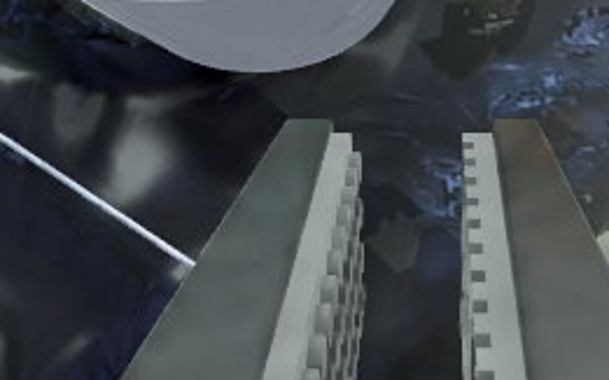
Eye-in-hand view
[request] Using depth, how far is pixel (169, 185) from pixel (201, 101)?
[reply] 3.1 cm.
[request] How much farther into the scene does pixel (201, 101) lie than pixel (481, 355)?
[reply] 26.6 cm.
[request] How far are pixel (481, 355) and pixel (253, 85) from each other?
[reply] 27.3 cm.
